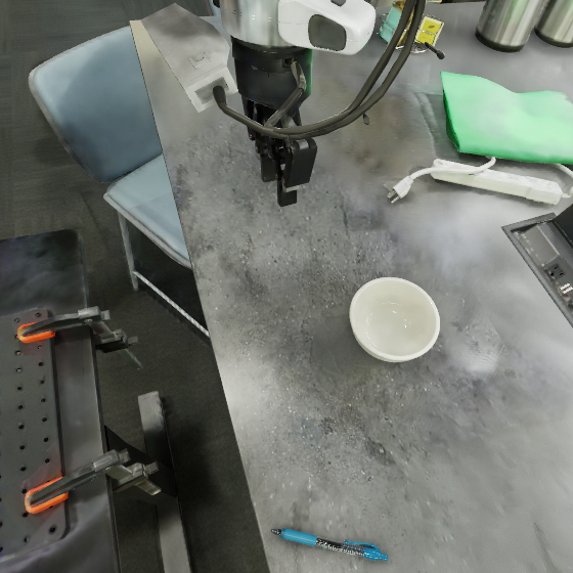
<question>whats closer to the camera the steel airpot at pixel (510, 24) or the white power strip at pixel (464, 172)</question>
<answer>white power strip</answer>
<question>Please compare the white bowl at pixel (393, 328) and the surface at (121, 183) and say which is nearer to the camera.</question>
<answer>white bowl at pixel (393, 328)</answer>
<question>20 inches — is the green bag at pixel (501, 113) closer than that to the camera?</question>
<answer>Nope</answer>
<question>Of the two, the surface at (111, 298) and the surface at (119, 186), which one is farther back?</question>
<answer>surface at (111, 298)</answer>
<question>Which object has the greater depth, the surface at (245, 218) or the surface at (175, 444)?</question>
<answer>surface at (175, 444)</answer>
<question>For this image, determine the depth of the surface at (319, 430). (in inches) Number only.</question>
<answer>22.6</answer>
<question>At what distance from the camera does the surface at (344, 364) appear? (in inches) Number only.</question>
<answer>24.4</answer>
